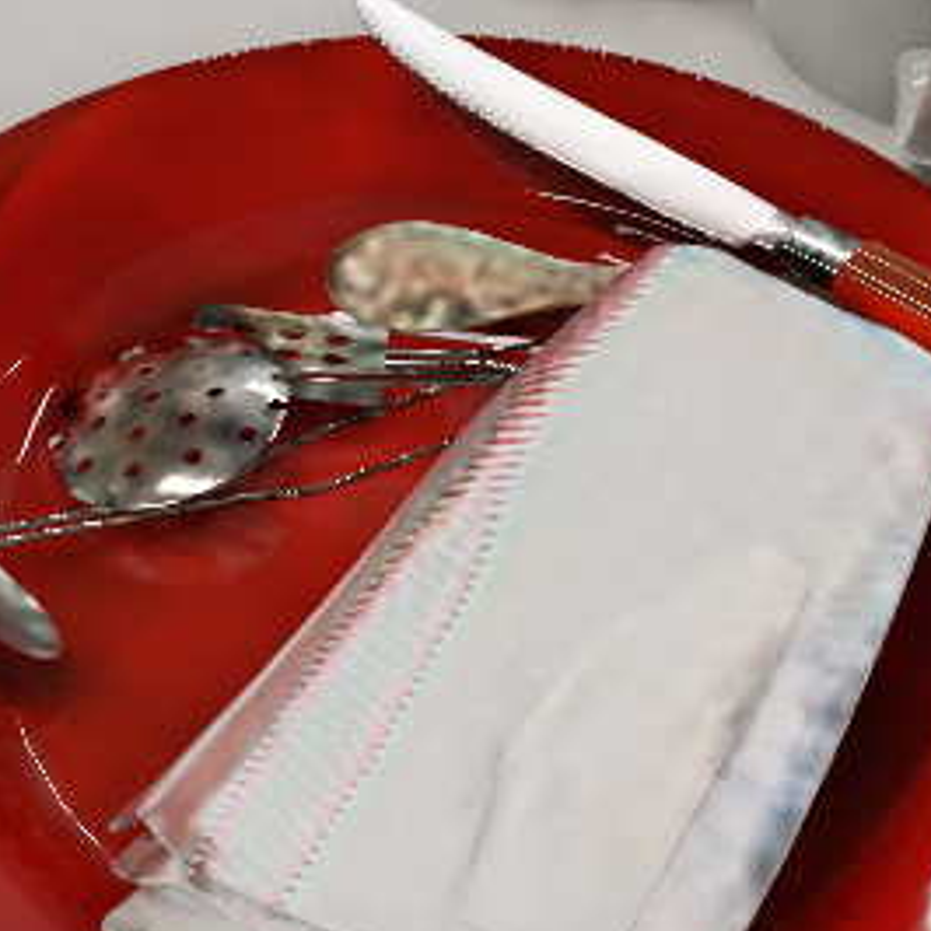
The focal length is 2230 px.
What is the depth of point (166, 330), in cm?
42.9
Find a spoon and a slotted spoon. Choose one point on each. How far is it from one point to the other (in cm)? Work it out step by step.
Spoon: at (470, 288), depth ≈ 43.4 cm
Slotted spoon: at (124, 393), depth ≈ 40.4 cm
Gap across the image ≈ 6.6 cm
Depth gap = 43.4 - 40.4 = 3.0 cm
Distance = sqrt(gap across the image^2 + depth gap^2) = sqrt(6.6^2 + 3.0^2) = 7.2 cm
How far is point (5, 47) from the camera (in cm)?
48.2
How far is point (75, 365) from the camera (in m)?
0.42
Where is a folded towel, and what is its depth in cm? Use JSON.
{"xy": [519, 649], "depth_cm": 34.6}
